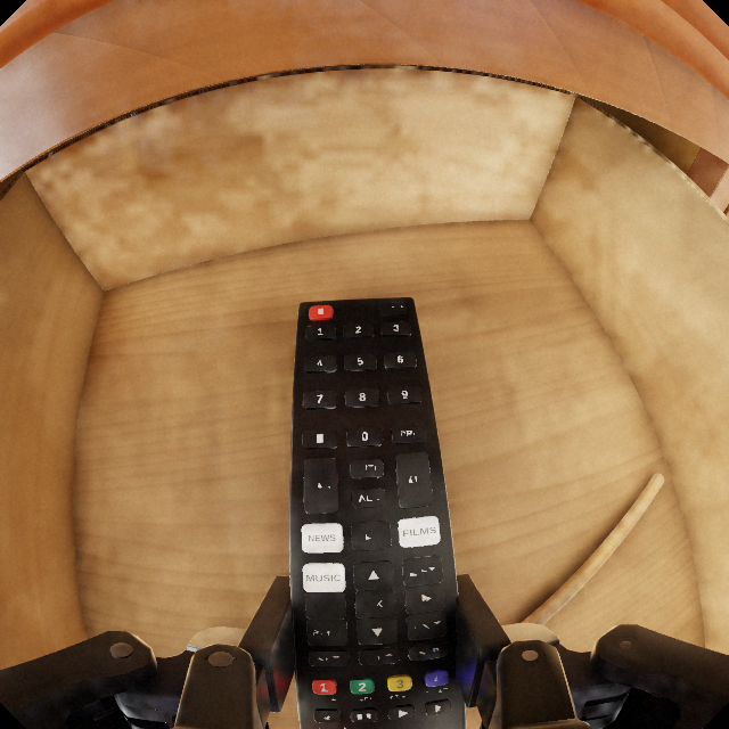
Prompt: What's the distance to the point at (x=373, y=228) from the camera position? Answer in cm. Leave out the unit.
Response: 21.2

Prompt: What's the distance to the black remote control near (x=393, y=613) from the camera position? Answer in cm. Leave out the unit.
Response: 6.8

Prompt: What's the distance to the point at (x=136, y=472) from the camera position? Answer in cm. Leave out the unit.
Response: 13.4

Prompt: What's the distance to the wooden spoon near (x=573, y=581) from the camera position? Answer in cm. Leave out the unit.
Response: 10.6

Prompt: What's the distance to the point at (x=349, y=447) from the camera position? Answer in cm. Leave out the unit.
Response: 9.1

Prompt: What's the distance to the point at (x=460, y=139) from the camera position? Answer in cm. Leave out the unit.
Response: 16.3

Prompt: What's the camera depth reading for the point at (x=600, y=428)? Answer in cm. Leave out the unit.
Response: 14.8

